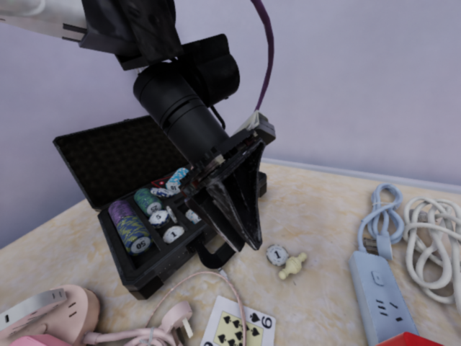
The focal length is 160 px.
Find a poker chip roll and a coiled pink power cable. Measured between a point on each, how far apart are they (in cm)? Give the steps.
Poker chip roll: pixel (136, 233), depth ≈ 26.2 cm
Coiled pink power cable: pixel (130, 334), depth ≈ 20.0 cm
Difference across the image ≈ 10.7 cm
Depth difference = 26.2 − 20.0 = 6.2 cm
Distance = √(difference across the image² + depth difference²) = √(10.7² + 6.2²) = 12.4 cm
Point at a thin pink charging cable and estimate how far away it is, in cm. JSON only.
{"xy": [243, 322], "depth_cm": 20.4}
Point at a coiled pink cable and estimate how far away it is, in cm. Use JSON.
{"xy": [168, 329], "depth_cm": 19.4}
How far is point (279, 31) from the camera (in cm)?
38.1
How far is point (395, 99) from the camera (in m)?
0.361
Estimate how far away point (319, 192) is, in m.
0.414
